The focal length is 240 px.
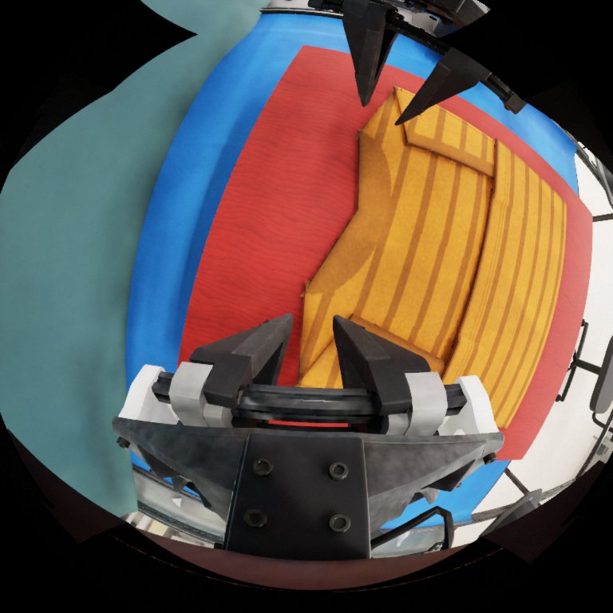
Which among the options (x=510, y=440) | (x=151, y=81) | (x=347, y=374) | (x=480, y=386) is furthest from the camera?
(x=510, y=440)

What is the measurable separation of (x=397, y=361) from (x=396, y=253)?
115 mm

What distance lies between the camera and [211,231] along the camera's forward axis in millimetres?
182

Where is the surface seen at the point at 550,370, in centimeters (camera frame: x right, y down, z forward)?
(31.0, 8.2, 18.7)

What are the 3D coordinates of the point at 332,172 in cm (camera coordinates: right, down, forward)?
(2.1, -10.8, 17.4)

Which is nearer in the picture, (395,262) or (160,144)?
(395,262)

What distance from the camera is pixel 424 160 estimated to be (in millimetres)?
165

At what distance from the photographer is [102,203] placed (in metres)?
0.185

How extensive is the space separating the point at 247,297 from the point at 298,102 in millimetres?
185

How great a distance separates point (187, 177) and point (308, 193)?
0.591 ft

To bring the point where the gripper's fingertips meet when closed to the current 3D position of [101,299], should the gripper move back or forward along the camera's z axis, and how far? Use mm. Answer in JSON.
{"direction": "forward", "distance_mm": 60}

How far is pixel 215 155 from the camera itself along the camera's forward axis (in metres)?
0.243

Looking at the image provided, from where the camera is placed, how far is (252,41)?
0.705 feet

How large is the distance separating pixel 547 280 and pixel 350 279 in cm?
22.9

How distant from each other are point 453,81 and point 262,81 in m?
0.277

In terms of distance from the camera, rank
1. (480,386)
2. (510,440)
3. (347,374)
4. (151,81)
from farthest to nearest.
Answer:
(510,440) → (151,81) → (347,374) → (480,386)

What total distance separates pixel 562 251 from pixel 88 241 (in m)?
0.539

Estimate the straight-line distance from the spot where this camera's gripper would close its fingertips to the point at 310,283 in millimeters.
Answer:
31

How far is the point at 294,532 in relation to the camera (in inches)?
1.24

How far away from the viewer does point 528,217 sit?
16.1 centimetres

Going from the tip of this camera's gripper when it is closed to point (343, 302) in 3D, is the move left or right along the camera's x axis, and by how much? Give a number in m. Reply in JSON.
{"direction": "right", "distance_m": 0.024}

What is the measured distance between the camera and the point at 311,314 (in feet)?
0.598

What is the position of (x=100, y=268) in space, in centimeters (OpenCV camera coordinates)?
(-24.5, -4.5, 21.1)

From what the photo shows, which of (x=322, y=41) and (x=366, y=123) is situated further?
(x=322, y=41)

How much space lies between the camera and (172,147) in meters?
0.242

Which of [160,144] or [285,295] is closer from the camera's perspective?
[285,295]

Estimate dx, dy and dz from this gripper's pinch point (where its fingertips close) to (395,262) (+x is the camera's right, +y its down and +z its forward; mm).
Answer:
(64, -43, 12)
